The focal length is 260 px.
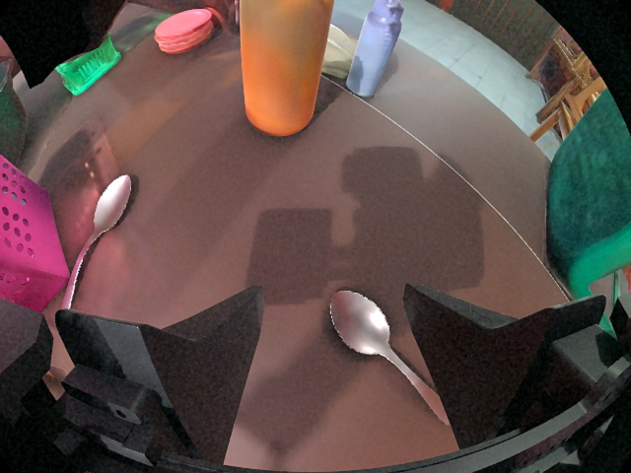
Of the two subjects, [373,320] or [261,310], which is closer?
[261,310]

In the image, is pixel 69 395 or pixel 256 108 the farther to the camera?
pixel 256 108

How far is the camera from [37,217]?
153mm

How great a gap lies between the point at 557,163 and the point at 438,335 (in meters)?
0.502

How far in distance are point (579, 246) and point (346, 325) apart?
0.322m

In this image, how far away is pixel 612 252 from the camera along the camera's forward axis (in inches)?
6.34

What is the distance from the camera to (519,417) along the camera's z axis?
0.133 ft

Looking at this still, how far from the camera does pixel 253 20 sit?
12.3 centimetres

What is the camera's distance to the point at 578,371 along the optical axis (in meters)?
0.028

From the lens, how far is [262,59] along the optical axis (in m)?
0.150

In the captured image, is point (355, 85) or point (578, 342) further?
point (355, 85)

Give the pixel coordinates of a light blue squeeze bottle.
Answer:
[365, 66]

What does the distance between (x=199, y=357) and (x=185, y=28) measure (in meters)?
0.383

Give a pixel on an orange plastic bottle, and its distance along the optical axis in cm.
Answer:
(295,42), 13.8 cm

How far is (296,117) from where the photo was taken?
21.1 cm

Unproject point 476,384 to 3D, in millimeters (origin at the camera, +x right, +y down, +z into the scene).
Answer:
(45, 41, 56)

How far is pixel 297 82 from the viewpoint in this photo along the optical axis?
172 millimetres

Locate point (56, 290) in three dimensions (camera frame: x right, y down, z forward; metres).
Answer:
(-0.239, 0.050, 0.157)

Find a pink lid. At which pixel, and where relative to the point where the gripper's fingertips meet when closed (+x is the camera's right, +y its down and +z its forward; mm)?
(181, 23), offset (-192, -318, 136)

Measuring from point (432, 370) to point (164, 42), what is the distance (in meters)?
0.422
